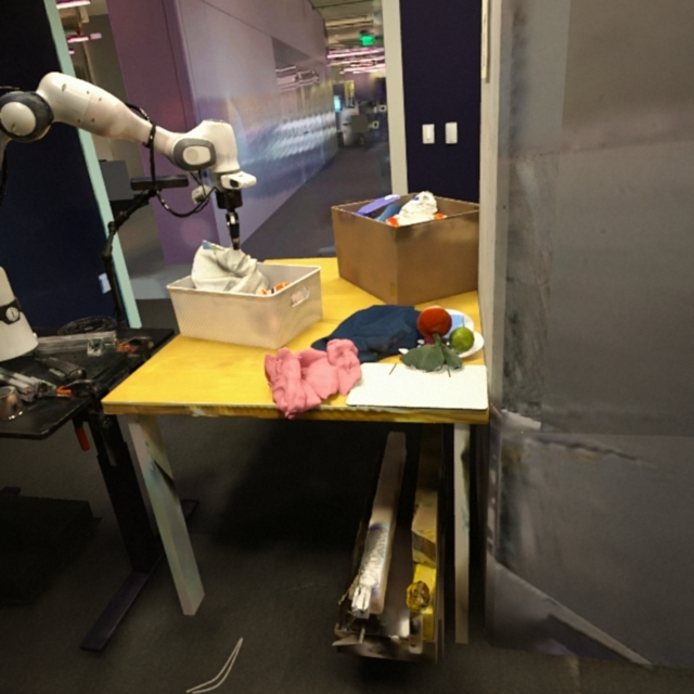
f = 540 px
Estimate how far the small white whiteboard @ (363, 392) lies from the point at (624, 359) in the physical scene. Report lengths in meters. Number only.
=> 0.5
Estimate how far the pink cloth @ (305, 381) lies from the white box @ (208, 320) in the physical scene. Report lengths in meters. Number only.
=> 0.5
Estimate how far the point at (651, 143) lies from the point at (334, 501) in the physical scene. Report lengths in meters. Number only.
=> 1.5
